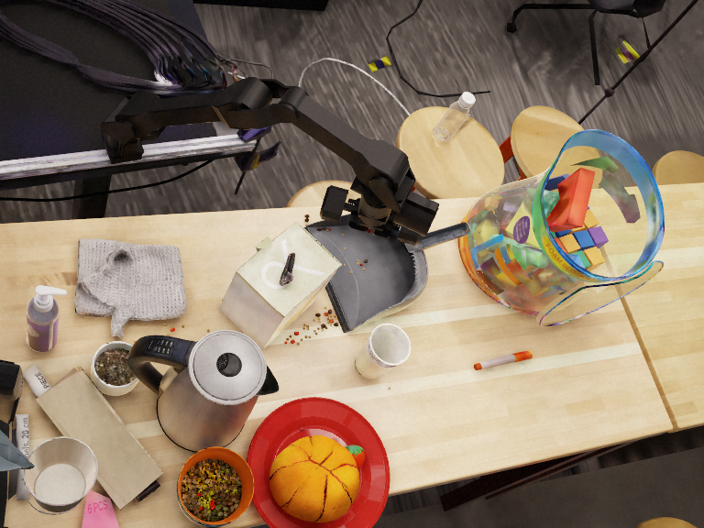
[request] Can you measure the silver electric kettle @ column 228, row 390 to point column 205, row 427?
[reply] 0.3 feet
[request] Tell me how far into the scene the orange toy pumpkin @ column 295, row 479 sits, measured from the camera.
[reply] 4.2 feet
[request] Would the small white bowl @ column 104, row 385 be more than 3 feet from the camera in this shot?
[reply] yes
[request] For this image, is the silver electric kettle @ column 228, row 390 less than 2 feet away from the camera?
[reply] no
